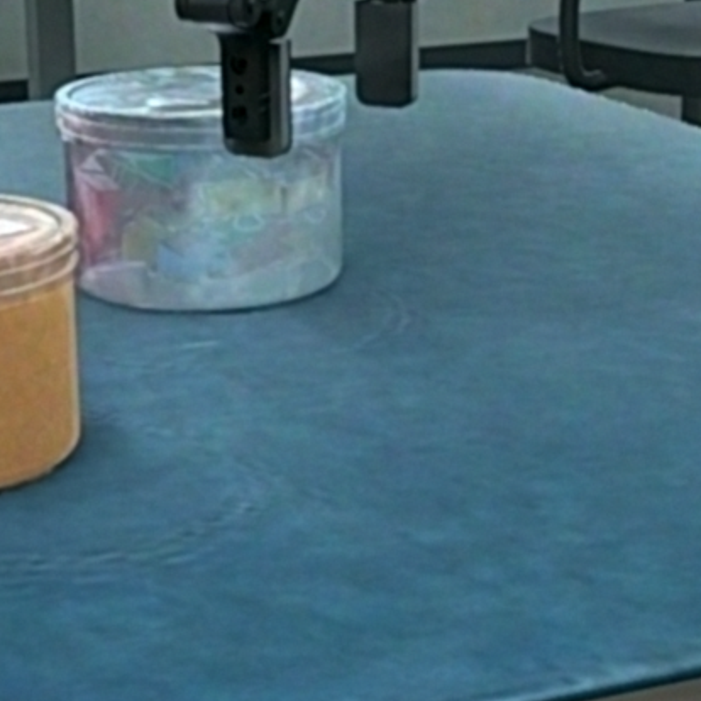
What's the camera depth reading for the spot at (0, 227)? Answer: Around 55.0 centimeters.
What's the camera depth reading for the spot at (193, 14)? Answer: Around 62.9 centimeters.
What's the camera depth reading for the spot at (276, 139)? Answer: Around 65.6 centimeters.
What's the camera depth reading for the spot at (278, 75)? Answer: Around 65.0 centimeters.
